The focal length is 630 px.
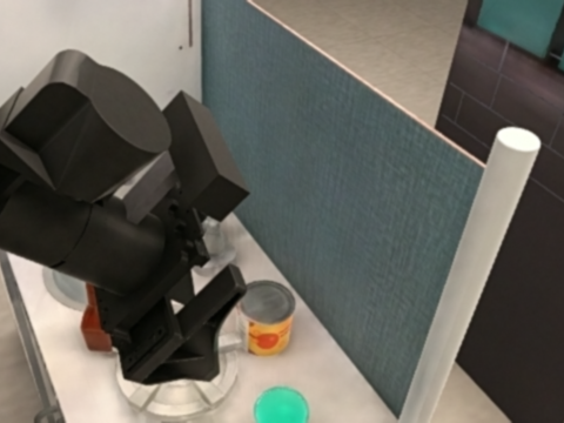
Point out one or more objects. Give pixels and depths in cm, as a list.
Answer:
- food can (259, 331): 66.1 cm

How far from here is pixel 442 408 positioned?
1228 mm

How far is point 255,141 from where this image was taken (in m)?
0.747

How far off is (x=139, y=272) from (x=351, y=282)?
303 millimetres

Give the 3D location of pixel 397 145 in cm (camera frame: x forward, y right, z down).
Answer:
(51.6, 9.3, -5.4)

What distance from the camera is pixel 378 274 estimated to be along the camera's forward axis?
0.595m

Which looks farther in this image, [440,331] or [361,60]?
[361,60]

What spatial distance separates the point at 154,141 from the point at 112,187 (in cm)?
3.3

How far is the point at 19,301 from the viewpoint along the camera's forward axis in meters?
0.892

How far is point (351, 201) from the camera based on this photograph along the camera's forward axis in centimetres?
60.0

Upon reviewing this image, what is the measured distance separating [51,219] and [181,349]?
13.4cm

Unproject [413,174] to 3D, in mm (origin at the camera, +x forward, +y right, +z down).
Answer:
(510, 104, -29)

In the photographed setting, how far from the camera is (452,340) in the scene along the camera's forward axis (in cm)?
45.8

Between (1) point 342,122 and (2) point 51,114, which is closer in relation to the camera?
(2) point 51,114

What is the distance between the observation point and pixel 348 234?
2.043 ft

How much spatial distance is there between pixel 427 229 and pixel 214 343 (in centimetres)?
20.0

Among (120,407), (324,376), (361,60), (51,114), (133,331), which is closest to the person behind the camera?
(51,114)

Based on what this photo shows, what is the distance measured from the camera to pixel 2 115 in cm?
32.4
